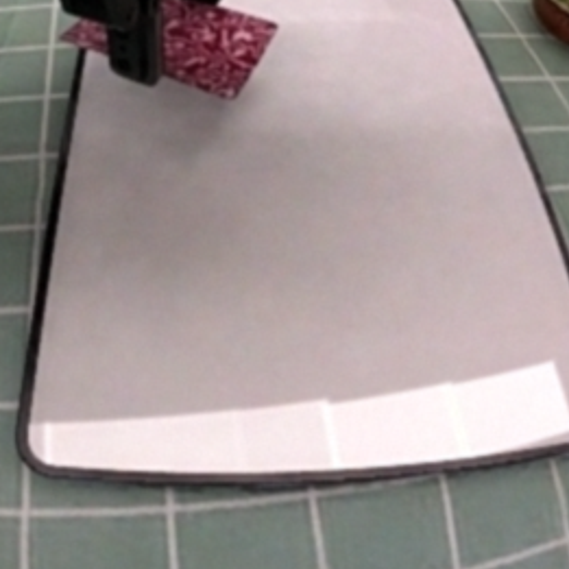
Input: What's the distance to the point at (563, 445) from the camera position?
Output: 0.223 meters.
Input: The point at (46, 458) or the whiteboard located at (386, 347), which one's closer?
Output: The point at (46, 458).
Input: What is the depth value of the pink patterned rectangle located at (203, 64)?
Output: 0.254 meters.
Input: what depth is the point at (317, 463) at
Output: 0.210 meters.
